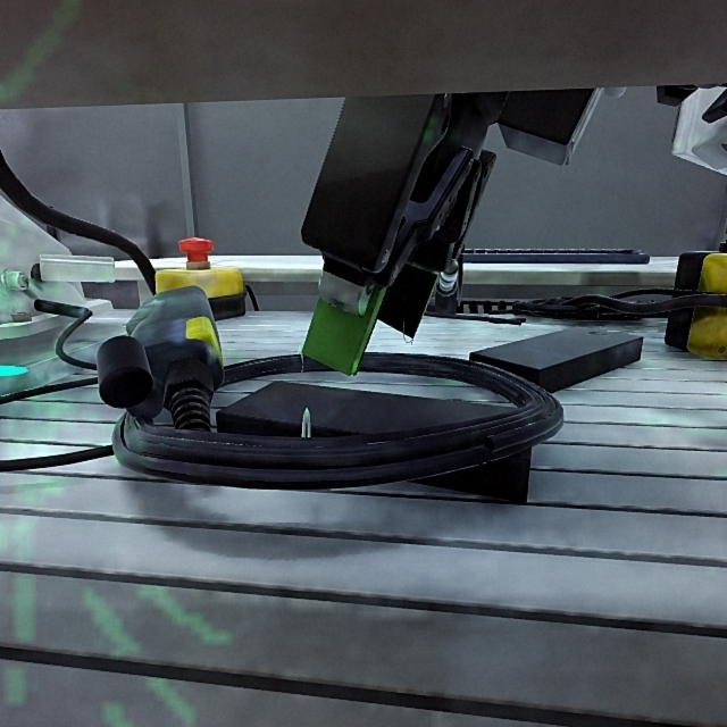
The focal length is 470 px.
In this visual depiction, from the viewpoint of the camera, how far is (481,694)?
11.3cm

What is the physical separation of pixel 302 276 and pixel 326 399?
408mm

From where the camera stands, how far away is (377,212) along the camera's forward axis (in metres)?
0.14

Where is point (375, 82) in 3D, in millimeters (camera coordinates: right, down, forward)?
(2, -55, 92)

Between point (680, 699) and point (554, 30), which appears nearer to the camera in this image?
point (554, 30)

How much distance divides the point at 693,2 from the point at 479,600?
5.63 inches

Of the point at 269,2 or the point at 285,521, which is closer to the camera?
the point at 269,2

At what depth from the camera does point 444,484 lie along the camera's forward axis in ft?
0.66

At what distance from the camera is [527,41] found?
2.88 inches

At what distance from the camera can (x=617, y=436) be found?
252 millimetres

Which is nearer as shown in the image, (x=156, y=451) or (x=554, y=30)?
(x=554, y=30)

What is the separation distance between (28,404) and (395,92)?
31.9cm

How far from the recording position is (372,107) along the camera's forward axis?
0.440 ft

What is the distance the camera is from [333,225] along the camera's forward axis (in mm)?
143

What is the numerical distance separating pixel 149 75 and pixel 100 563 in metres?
0.15

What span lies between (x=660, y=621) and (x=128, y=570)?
0.538ft

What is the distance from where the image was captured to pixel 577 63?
0.08 metres

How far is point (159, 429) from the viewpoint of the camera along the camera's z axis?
7.27 inches

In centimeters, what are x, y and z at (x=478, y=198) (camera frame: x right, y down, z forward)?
(6.3, -9.0, 25.4)

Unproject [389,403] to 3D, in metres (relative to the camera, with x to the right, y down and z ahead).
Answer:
(0.013, 0.021, 0.245)

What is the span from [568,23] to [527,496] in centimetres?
17.0

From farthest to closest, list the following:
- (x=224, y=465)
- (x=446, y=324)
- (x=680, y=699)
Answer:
(x=446, y=324), (x=224, y=465), (x=680, y=699)

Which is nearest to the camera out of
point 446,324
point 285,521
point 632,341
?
point 285,521
